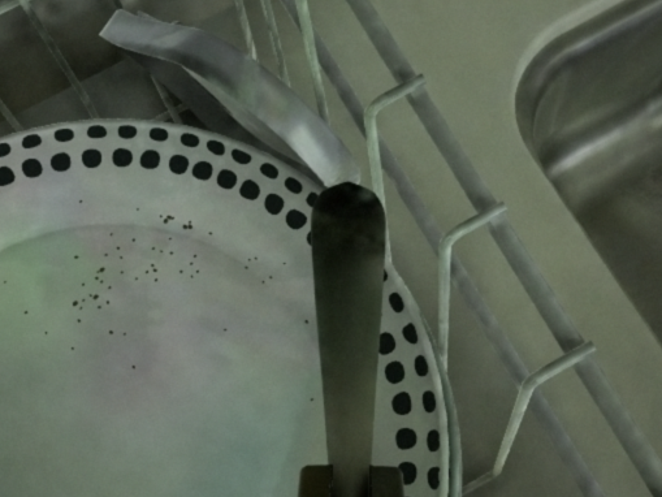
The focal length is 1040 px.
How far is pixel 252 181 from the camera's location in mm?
403

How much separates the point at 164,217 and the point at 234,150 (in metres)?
0.04

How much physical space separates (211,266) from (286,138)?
7.0 centimetres

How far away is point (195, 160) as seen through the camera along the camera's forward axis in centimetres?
40.9

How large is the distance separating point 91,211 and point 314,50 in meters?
0.12

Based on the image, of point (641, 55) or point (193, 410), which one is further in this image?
point (641, 55)

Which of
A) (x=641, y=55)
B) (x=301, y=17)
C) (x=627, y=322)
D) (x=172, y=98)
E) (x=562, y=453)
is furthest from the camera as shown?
(x=641, y=55)

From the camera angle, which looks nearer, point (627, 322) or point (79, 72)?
point (627, 322)

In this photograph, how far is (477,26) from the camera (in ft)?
1.71

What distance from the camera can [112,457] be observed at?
0.39 m

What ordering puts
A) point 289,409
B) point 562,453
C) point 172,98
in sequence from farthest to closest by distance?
point 172,98
point 289,409
point 562,453

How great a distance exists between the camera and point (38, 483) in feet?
1.26

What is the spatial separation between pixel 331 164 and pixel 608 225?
0.30 metres

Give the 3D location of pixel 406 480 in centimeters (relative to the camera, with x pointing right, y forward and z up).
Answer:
(2.6, 35.9, -8.0)

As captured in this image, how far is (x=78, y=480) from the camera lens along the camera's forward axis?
1.259 ft

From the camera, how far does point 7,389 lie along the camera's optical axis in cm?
39.9

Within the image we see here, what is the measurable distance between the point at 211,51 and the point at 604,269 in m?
0.21

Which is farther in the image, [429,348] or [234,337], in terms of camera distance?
[234,337]

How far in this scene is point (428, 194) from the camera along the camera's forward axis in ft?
1.62

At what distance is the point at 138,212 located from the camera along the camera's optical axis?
41.3cm

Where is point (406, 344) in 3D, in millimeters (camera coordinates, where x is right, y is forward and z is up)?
(27, 374, -34)

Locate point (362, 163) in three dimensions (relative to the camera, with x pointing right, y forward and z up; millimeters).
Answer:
(15, 502, 41)

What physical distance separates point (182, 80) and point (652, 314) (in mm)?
299
